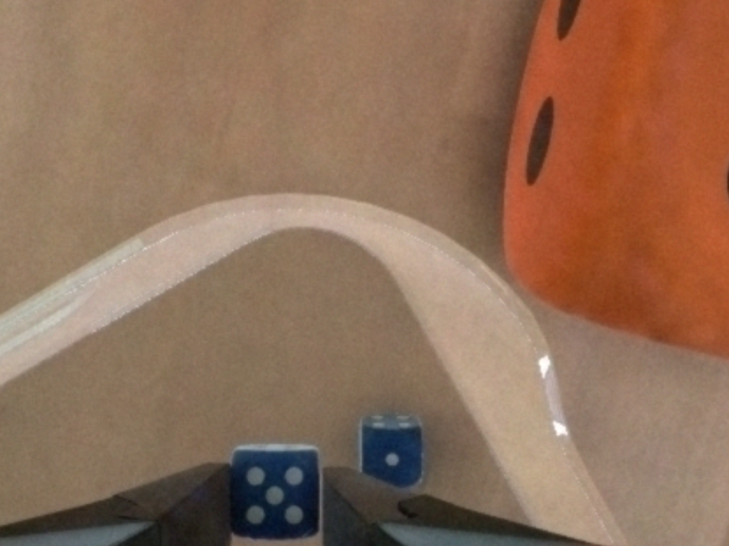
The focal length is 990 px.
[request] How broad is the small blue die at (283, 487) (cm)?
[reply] 1.4
